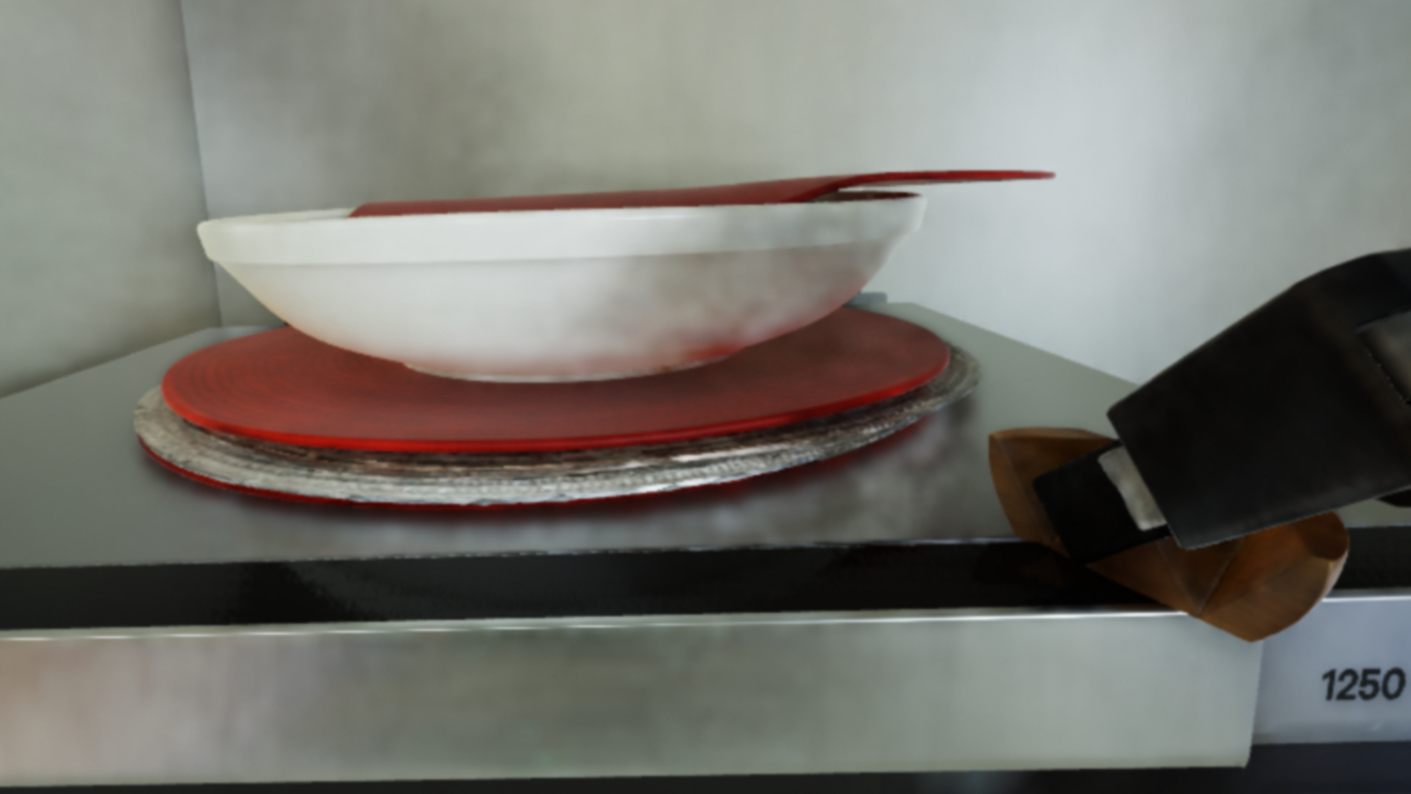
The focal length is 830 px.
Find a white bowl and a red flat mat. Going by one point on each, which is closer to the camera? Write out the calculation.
White bowl: at (383, 276), depth ≈ 27.0 cm
Red flat mat: at (888, 352), depth ≈ 36.4 cm
Compare the depths: 27.0 < 36.4
Closer: white bowl
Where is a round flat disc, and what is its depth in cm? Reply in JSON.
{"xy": [203, 457], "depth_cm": 28.4}
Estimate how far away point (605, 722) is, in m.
0.189
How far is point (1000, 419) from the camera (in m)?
0.315
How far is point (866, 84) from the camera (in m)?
0.633
